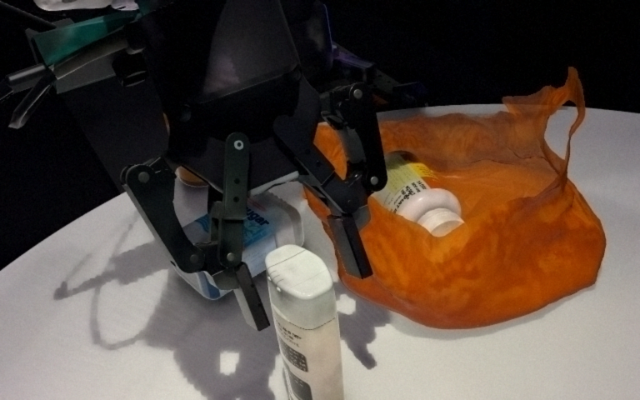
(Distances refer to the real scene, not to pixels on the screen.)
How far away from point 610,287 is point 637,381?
8.5 cm

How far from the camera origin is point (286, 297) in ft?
1.179

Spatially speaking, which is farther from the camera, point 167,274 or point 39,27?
point 39,27

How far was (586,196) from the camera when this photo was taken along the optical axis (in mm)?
593

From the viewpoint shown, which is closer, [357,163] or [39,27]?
[357,163]

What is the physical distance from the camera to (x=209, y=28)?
318 mm

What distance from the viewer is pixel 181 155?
13.46 inches

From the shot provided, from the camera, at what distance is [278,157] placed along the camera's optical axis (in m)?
0.360

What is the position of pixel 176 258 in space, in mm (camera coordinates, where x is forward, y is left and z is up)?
(339, 71, -29)

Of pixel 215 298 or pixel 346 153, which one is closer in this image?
pixel 346 153

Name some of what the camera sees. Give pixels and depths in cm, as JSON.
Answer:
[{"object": "shampoo bottle", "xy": [318, 349], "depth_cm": 37.3}]

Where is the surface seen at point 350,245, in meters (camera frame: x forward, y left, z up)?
(0.381, -0.017, -0.025)

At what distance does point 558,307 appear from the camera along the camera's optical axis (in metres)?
0.491

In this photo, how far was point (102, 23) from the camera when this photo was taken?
0.377 metres

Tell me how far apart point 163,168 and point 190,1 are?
0.081m

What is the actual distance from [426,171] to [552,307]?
0.140 metres

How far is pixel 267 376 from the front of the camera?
0.463 m

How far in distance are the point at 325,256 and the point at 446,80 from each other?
0.595m
